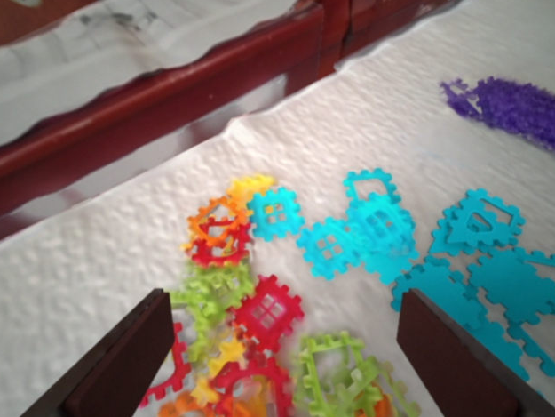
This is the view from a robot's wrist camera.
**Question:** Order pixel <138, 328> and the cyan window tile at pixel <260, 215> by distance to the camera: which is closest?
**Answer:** pixel <138, 328>

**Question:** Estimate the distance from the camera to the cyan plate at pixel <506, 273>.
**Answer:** 19.4 centimeters

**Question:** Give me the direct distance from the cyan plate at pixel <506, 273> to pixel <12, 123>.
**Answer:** 89.0 centimeters

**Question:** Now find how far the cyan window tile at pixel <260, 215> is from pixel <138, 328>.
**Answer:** 17.0 centimeters

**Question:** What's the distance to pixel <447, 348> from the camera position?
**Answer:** 6.5 centimeters

